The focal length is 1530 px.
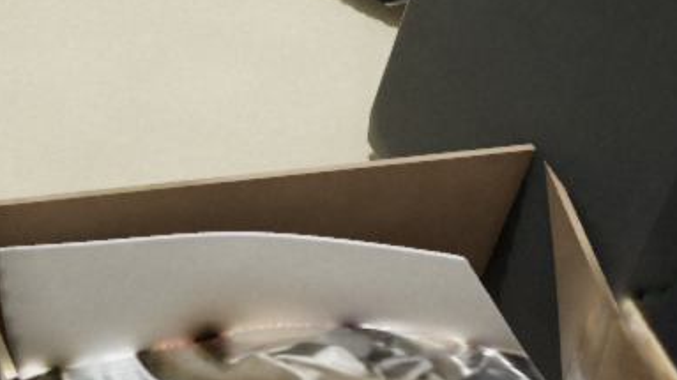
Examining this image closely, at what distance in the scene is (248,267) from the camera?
0.96 m

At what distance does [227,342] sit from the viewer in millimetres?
902

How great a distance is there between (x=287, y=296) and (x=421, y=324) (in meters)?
0.09

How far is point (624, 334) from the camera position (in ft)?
3.13

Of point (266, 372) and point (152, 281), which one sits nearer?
point (266, 372)

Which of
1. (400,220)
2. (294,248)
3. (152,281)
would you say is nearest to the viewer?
(152,281)

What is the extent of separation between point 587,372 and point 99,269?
32.8 centimetres

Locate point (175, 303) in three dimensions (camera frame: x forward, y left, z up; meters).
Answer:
(0.926, 0.099, -0.069)

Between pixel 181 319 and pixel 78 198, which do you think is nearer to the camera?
pixel 181 319

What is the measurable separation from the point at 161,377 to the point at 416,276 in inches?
8.99

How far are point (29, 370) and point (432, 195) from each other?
35.8 cm

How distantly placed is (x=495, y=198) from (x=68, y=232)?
1.053ft

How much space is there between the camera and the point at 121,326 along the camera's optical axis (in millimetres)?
913

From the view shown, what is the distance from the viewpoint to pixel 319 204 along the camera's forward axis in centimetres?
108.7

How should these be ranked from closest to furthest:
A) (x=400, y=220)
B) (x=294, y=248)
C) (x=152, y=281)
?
1. (x=152, y=281)
2. (x=294, y=248)
3. (x=400, y=220)

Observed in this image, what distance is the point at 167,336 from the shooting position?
2.969ft

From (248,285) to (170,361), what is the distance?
0.261 ft

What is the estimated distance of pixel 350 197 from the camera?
3.586 feet

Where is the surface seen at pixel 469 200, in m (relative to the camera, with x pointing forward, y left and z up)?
(1.133, -0.096, -0.008)

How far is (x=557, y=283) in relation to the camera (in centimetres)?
108.5

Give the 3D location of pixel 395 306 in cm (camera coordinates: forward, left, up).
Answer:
(98.7, -3.7, -7.5)

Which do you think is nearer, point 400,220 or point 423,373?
point 423,373

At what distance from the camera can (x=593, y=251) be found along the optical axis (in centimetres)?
102.6
